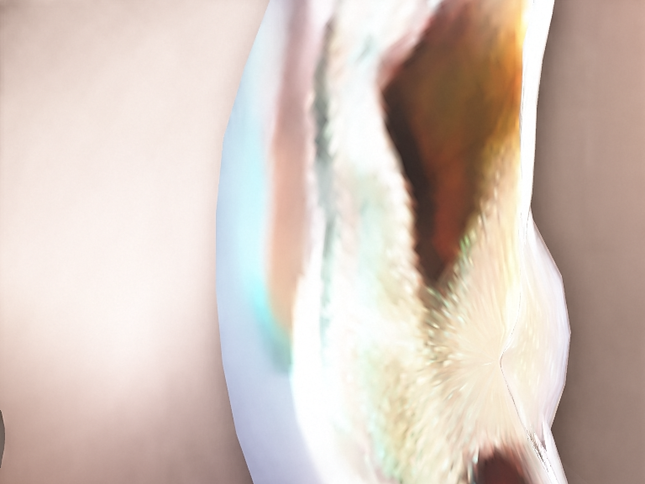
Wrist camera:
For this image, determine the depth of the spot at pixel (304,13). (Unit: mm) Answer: 110 millimetres
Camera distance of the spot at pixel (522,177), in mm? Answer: 98 millimetres
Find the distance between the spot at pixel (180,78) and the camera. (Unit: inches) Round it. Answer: 5 inches
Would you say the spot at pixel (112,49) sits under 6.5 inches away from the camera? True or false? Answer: true
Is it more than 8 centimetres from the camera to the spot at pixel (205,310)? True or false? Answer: true
